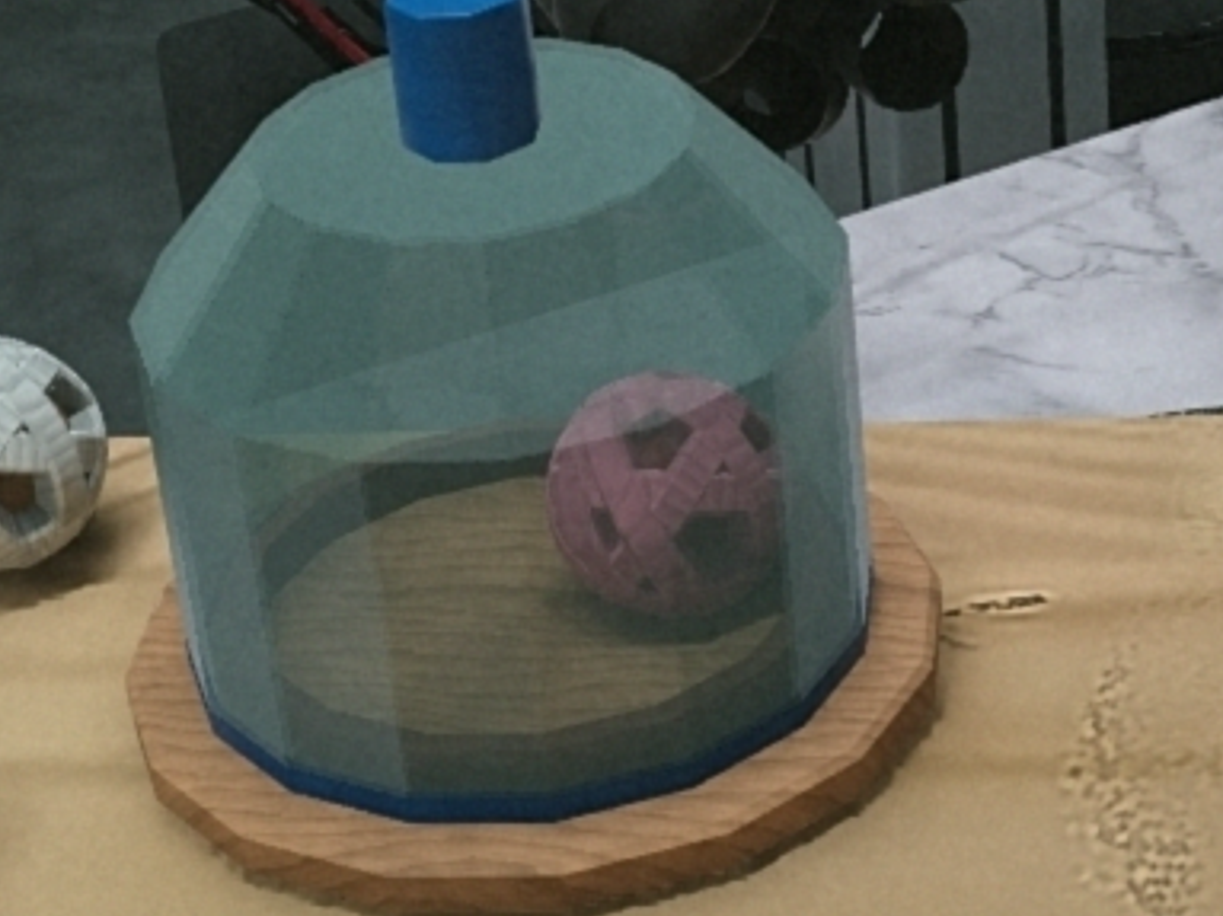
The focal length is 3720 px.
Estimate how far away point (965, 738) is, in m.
0.606
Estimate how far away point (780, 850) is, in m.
0.584
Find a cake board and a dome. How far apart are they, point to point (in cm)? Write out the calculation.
Cake board: at (212, 796), depth ≈ 59.1 cm
Dome: at (525, 493), depth ≈ 54.9 cm
Difference in the image plane ≈ 7.2 cm
Depth difference = 59.1 − 54.9 = 4.2 cm
Total distance = √(difference in the image plane² + depth difference²) = √(7.2² + 4.2²) = 8.3 cm
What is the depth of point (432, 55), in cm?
56.7
